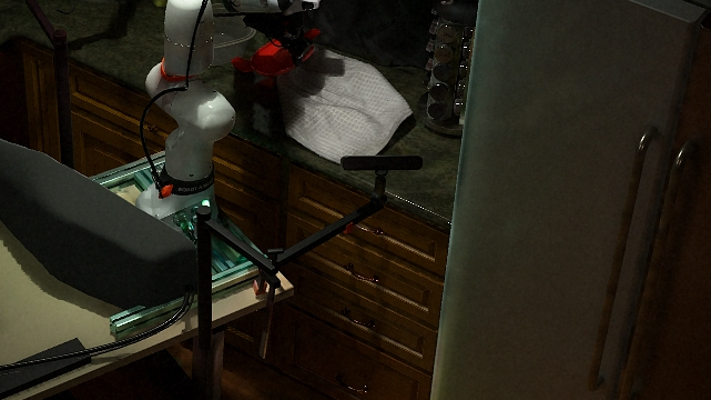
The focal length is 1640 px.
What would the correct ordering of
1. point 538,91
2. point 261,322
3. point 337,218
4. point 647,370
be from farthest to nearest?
1. point 261,322
2. point 337,218
3. point 647,370
4. point 538,91

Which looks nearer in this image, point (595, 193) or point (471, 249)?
point (595, 193)

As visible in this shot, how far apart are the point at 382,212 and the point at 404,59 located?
53.3cm

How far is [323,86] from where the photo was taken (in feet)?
14.054

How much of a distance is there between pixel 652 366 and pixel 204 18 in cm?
123.4

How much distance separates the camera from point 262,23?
4.065 m

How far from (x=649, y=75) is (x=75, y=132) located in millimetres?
1913

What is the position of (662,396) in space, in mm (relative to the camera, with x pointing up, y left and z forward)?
(-429, -673, 3595)

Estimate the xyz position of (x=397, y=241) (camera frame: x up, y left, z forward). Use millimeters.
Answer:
(-103, -104, 4066)

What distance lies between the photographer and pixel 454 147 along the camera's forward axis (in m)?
4.126

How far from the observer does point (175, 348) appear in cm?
481.1

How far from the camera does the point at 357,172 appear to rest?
4.025 meters

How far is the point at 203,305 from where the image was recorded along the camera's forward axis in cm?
367.2

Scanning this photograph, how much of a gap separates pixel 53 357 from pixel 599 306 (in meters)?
1.199

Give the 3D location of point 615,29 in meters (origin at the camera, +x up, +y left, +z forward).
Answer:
(0.327, -0.498, 3.148)

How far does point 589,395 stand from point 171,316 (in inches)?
38.21

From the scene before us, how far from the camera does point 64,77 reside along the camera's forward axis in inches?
155.16

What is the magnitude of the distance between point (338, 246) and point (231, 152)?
1.206 ft

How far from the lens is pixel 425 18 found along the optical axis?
171.32 inches

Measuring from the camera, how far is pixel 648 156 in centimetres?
326.6

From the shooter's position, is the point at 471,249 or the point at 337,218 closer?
the point at 471,249

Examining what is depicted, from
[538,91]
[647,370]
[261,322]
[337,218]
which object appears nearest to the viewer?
[538,91]
